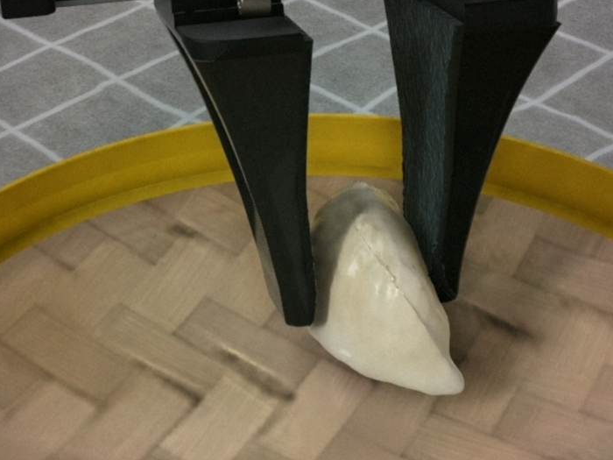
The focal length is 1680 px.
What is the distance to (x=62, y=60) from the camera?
24.42 inches

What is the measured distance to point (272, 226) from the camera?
349 mm

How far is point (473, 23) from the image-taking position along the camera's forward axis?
1.088ft

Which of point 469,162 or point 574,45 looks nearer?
point 469,162

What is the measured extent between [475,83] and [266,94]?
0.144 feet

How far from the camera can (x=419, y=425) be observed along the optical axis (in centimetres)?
36.7

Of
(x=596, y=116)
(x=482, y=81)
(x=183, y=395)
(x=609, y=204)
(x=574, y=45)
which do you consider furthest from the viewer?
(x=574, y=45)

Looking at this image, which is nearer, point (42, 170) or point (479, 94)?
point (479, 94)

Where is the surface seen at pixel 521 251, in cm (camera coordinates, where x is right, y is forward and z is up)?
(5.1, 39.8, -0.5)

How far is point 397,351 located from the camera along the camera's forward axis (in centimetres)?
35.7

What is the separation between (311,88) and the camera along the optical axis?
0.607 meters

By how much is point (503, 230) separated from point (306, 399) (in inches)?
2.64

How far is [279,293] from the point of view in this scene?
0.360m

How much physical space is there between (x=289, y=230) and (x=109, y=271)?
0.057 meters

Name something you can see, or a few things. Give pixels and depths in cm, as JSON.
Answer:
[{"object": "cream white dumpling", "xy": [393, 318], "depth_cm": 35.3}]

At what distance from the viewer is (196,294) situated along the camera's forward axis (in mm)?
388

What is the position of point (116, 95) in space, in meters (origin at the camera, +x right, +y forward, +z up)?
(-0.068, 0.601, 0.048)

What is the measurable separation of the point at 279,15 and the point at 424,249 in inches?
2.52
